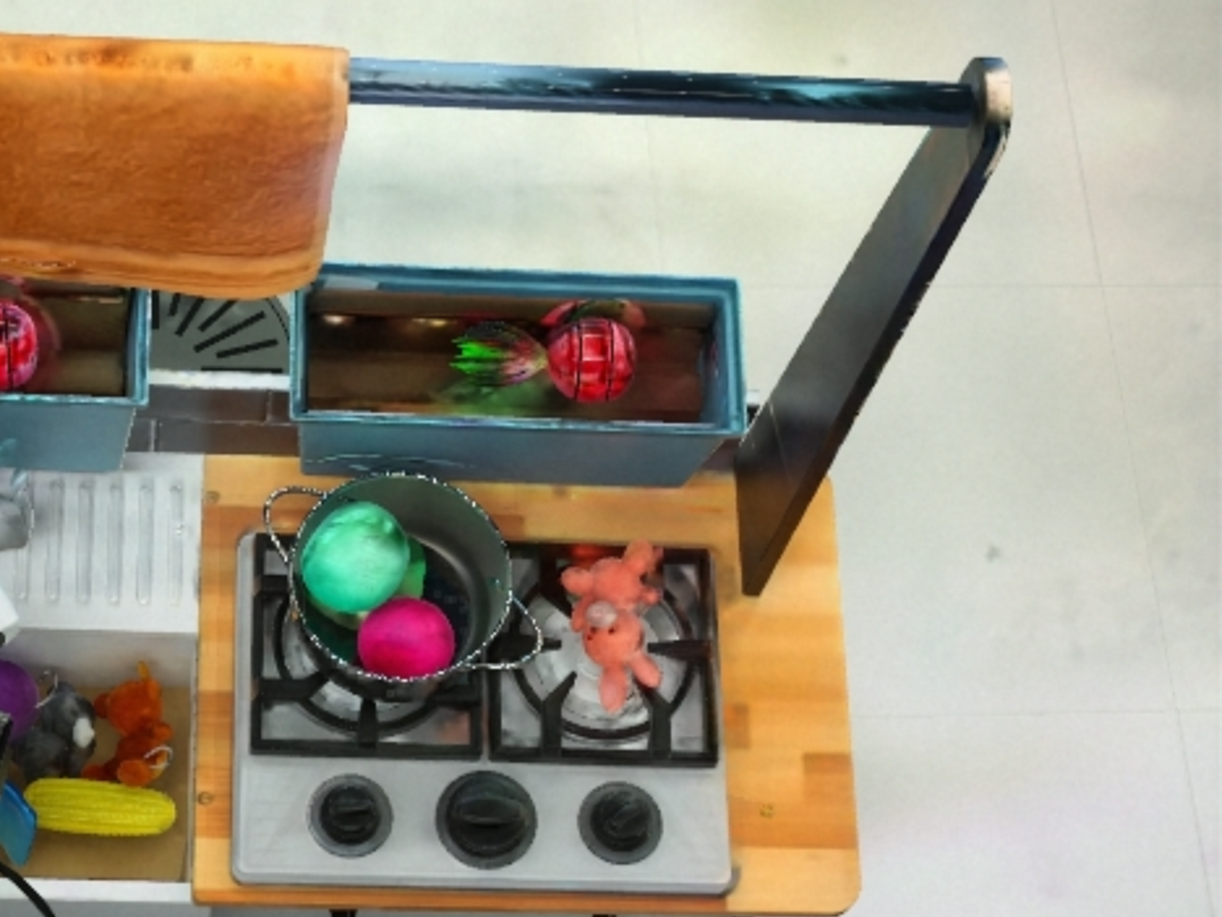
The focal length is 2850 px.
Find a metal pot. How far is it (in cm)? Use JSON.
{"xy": [471, 576], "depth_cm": 170.4}
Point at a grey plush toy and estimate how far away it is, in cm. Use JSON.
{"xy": [58, 711], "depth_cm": 174.7}
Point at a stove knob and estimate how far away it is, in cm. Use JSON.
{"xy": [345, 816], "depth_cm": 164.9}
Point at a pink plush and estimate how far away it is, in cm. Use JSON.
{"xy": [625, 643], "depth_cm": 168.5}
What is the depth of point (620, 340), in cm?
164.1
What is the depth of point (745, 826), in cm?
170.2
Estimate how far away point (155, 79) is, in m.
1.280
